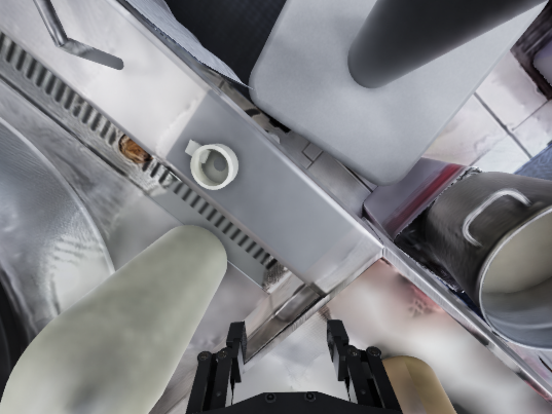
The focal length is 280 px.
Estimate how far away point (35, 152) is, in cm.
33.2
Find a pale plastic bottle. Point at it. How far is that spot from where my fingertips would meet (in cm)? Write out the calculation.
Where the fingertips would meet: pixel (286, 329), depth ≈ 17.2 cm
Pale plastic bottle: pixel (60, 374), depth ≈ 14.5 cm
Ahead = object depth - fingertip depth = 14.5 - 17.2 = -2.7 cm
Right of the fingertips ≈ -12.1 cm
Down from the fingertips ≈ 1.6 cm
Distance = √(ahead² + right² + down²) = √((-2.7)² + (-12.1)² + 1.6²) = 12.5 cm
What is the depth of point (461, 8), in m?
0.244
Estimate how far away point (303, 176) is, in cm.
24.5
